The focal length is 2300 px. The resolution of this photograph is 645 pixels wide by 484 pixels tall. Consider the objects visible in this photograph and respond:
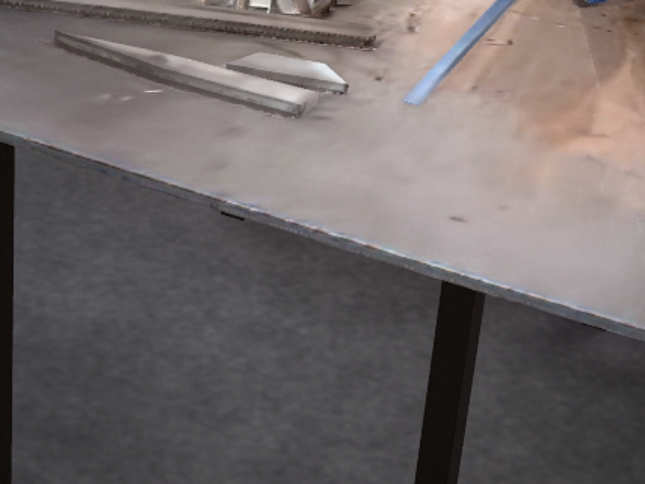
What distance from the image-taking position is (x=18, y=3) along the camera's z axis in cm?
358.8

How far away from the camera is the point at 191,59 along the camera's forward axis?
136.31 inches

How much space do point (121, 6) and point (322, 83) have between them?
360mm

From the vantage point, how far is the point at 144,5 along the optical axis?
3592 mm

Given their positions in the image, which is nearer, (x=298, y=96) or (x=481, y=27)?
(x=298, y=96)

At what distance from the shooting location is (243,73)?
3.471 metres

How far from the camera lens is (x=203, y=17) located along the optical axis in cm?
357.6

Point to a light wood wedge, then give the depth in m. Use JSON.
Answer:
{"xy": [304, 97], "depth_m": 3.397}

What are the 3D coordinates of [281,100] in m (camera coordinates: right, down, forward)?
(-0.060, -0.208, 3.386)

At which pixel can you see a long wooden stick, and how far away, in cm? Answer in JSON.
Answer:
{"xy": [231, 17], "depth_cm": 358.2}

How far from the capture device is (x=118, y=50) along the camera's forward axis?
346.7cm

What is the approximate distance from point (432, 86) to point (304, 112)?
0.219m

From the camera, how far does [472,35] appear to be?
142.94 inches

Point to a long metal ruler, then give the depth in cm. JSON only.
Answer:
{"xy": [476, 34], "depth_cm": 363.6}

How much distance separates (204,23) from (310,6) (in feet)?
0.617

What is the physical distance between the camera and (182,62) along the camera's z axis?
11.327ft

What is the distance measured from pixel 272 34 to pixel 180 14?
14.6cm

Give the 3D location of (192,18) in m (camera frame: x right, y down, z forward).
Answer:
(-0.202, -0.346, 3.575)
